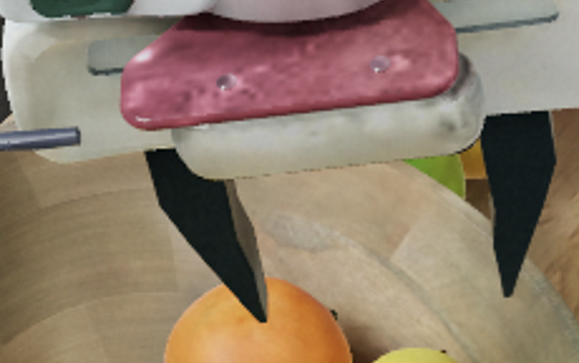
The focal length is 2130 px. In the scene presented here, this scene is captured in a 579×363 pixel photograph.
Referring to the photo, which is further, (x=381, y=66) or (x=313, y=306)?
(x=313, y=306)

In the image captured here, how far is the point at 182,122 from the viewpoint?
1.930 ft

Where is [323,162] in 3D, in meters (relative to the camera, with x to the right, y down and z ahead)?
(0.010, -0.005, 0.600)

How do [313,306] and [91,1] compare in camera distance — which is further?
[313,306]

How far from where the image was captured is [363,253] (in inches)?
35.67

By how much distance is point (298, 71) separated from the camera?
1.940 ft

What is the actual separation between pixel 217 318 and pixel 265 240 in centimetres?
7.3

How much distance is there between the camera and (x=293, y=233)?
911 millimetres

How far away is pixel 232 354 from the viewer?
0.838 m

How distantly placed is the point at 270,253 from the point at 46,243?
9.6cm

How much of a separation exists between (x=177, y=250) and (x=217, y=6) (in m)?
0.323

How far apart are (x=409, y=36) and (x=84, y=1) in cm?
9.3

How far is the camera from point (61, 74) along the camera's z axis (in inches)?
25.48

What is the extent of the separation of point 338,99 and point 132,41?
8.8cm

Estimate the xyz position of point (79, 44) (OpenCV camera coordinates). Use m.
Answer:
(-0.063, -0.041, 0.638)

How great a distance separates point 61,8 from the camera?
0.606 meters

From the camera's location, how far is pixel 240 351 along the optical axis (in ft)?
2.750

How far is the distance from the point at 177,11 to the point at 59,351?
32.0cm

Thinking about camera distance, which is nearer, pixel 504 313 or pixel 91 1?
pixel 91 1

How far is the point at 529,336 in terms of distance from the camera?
86.7cm

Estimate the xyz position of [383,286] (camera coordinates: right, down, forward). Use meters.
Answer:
(0.040, 0.044, 0.904)
